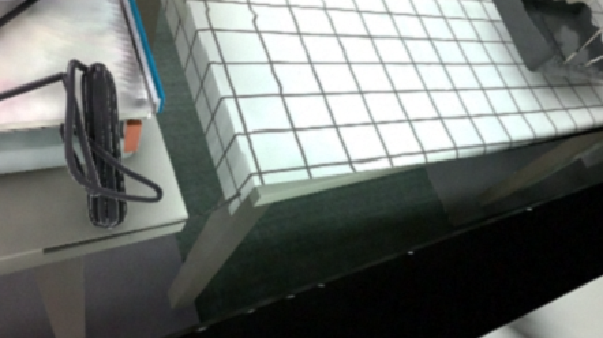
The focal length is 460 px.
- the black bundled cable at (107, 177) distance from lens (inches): 11.6
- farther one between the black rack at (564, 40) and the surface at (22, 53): black rack at (564, 40)
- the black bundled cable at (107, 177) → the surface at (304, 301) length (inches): 36.9
